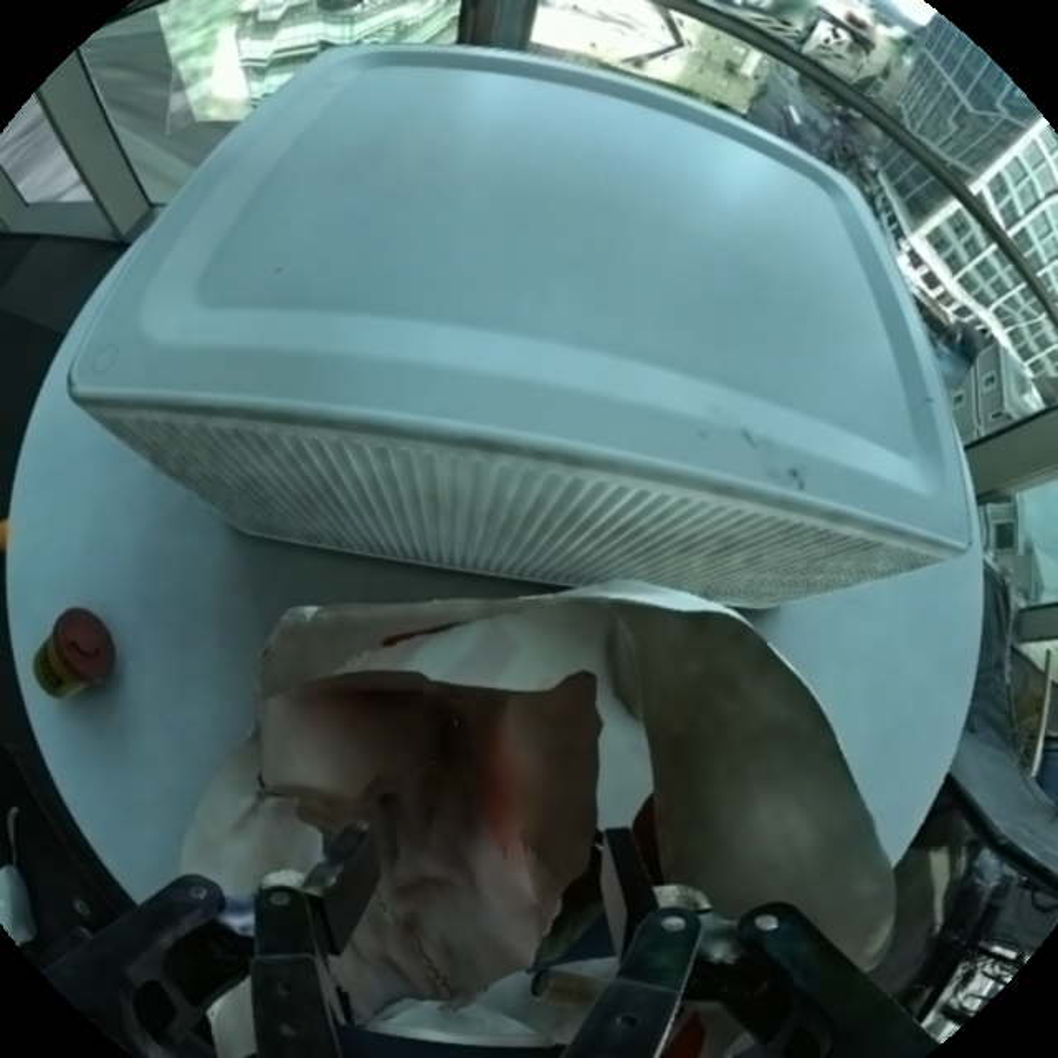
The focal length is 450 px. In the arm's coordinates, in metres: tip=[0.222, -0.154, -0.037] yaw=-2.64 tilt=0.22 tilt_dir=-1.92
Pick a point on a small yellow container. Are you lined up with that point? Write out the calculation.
Small yellow container: pixel (60, 671)
Where the gripper would land: (482, 812)
Gap right in the image ≈ -0.257 m
Gap up in the image ≈ 0.018 m
Image right, in the arm's axes = (cos(yaw), sin(yaw)) = (cos(-2.64), sin(-2.64)) = (-0.877, -0.481)
Image up, in the arm's axes = (-sin(yaw), cos(yaw)) = (0.481, -0.877)
Move = gap right × image right + gap up × image up = -0.257 × (-0.877, -0.481) + 0.018 × (0.481, -0.877) = (0.234, 0.108) m
Target = tip + move = (0.222, -0.154) + (0.234, 0.108) = (0.456, -0.046) m
Distance to move = √(0.234² + 0.108²) = 0.258 m
Lined up (within 0.02 m)? 0.258 ≥ 0.02, so no
